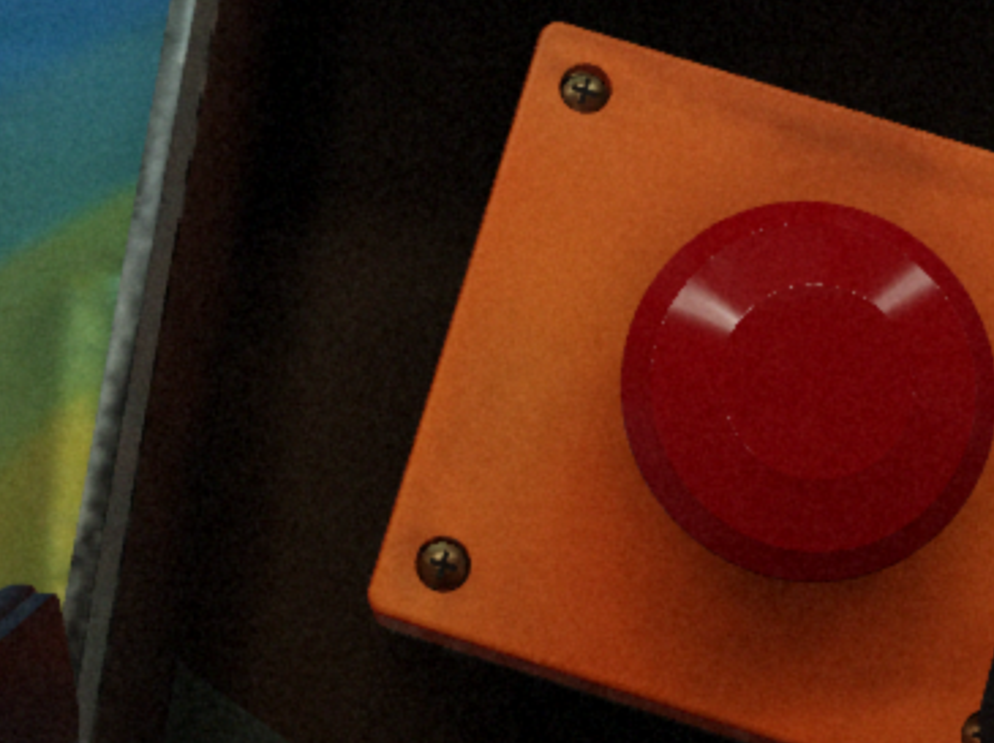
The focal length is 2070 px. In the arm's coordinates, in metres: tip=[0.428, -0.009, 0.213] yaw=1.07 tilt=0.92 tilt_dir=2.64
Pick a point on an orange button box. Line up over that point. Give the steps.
Orange button box: pixel (859, 333)
Where the gripper would land: (480, 653)
Gap right in the image ≈ 0.039 m
Gap up in the image ≈ 0.033 m
Image right, in the arm's axes = (cos(yaw), sin(yaw)) = (cos(1.07), sin(1.07)) = (0.480, 0.877)
Image up, in the arm's axes = (-sin(yaw), cos(yaw)) = (-0.877, 0.480)
Move = gap right * image right + gap up * image up = 0.039 * (0.480, 0.877) + 0.033 * (-0.877, 0.480) = (-0.010, 0.050) m
New position = tip + move = (0.428, -0.009) + (-0.010, 0.050) = (0.418, 0.041) m
Distance to move = sqrt((-0.010)^2 + 0.050^2) = 0.051 m
Lined up before the move (within 0.02 m)? 0.051 >= 0.02, so no
